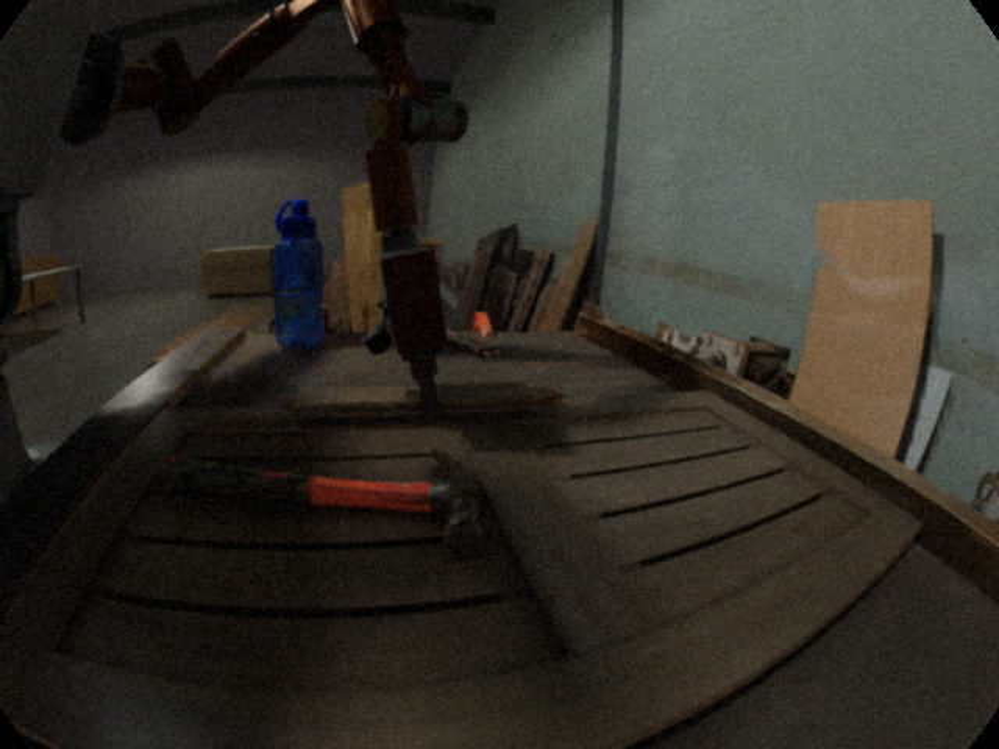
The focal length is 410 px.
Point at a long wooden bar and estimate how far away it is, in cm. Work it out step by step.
Location: (386, 398)
Edges: (282, 403), (563, 396)
Apparent span = √((563 - 282)² + (403 - 396)²) = 281 px
Real span ≈ 30.6 cm
Distance from the camera = focal length × real span / apparent span = 410 × 30.6 / 281 = 44.6 cm
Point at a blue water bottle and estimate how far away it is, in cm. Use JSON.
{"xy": [294, 259], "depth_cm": 62.8}
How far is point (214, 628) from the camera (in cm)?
15.9
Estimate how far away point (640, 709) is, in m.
0.144
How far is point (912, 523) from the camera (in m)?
0.254
